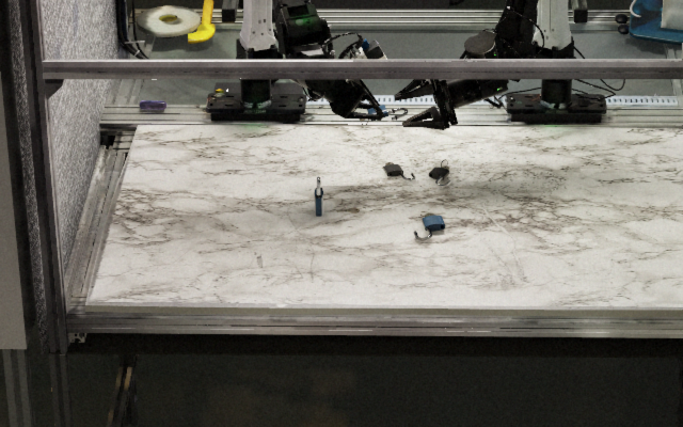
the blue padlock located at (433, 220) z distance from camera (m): 4.24
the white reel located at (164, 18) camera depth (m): 5.03
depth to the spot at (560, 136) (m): 4.57
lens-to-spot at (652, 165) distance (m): 4.45
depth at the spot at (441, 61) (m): 3.74
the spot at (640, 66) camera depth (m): 3.73
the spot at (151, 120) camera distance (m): 4.66
